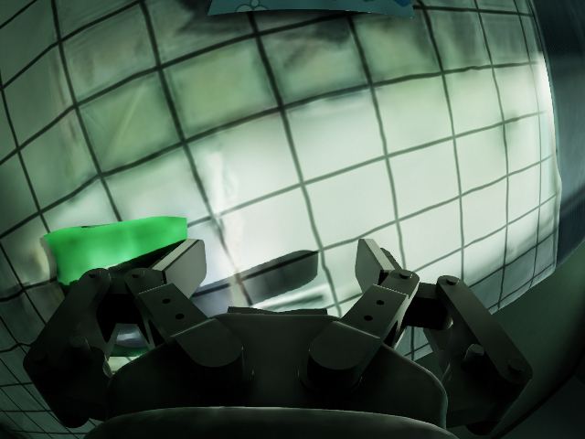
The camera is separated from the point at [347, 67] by 13cm.
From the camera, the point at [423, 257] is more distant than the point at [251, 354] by 11cm.
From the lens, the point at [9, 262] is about 12cm away.
